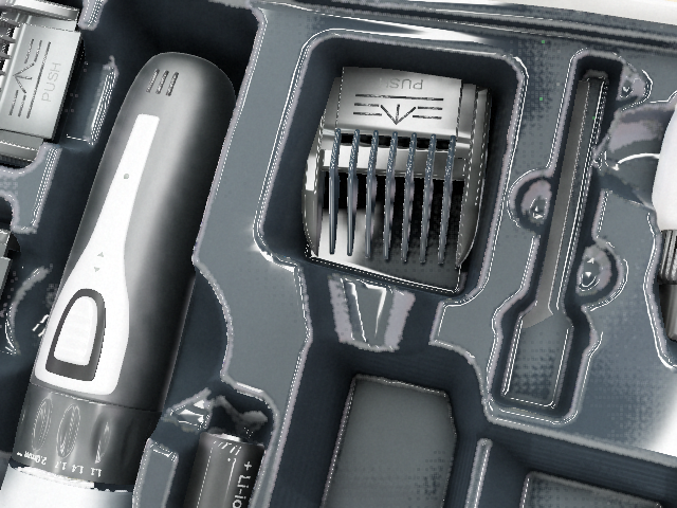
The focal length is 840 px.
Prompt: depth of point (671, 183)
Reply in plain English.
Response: Point (671, 183) sits about 193 mm away.

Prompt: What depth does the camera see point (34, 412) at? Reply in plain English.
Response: Depth: 216 mm.

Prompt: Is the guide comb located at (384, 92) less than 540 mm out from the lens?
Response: yes

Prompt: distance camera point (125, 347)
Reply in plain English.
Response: Approximately 217 mm.

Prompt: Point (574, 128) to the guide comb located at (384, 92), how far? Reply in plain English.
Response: approx 51 mm

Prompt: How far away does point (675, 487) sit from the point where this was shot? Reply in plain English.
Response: It's 195 mm away.

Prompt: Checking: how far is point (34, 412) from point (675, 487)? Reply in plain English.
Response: Around 160 mm.

